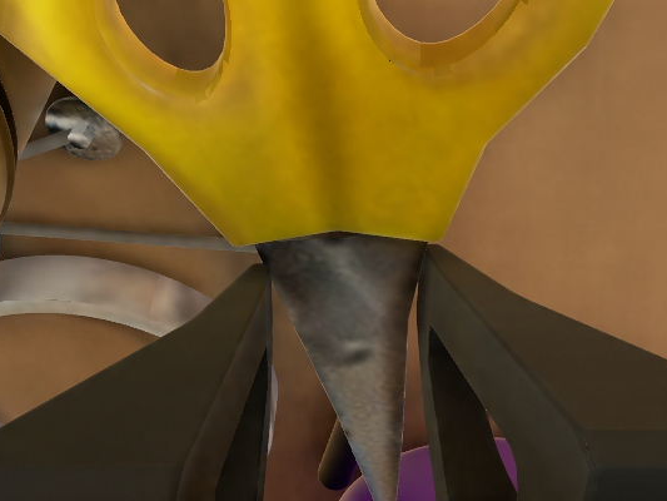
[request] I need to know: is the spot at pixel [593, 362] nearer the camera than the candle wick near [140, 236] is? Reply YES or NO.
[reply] YES
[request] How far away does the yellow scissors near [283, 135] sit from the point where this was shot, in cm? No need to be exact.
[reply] around 12 centimetres
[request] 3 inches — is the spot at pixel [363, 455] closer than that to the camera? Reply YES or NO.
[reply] NO
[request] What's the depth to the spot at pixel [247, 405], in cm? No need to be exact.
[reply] around 13 centimetres
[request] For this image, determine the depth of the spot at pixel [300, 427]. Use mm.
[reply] around 252 millimetres
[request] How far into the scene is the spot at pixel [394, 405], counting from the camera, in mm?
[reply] around 159 millimetres
